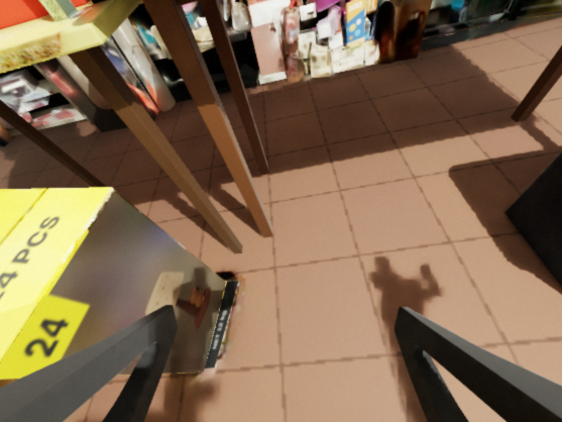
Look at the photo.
In this image, which is closer: pixel x=474, y=378 or pixel x=76, y=317?
pixel x=474, y=378
Between pixel x=48, y=267 and pixel x=26, y=130, what's closest to the camera?
pixel x=48, y=267
Not the pixel distance, the real one: how far is pixel x=474, y=378 from pixel x=76, y=317? Answer in cm.
around 51.5 cm
I want to know how far pixel x=91, y=66 is from the camera. Answer in cm.
around 37.9 cm
Let me know the depth of pixel x=403, y=345. Answer in cm.
around 9.3 cm
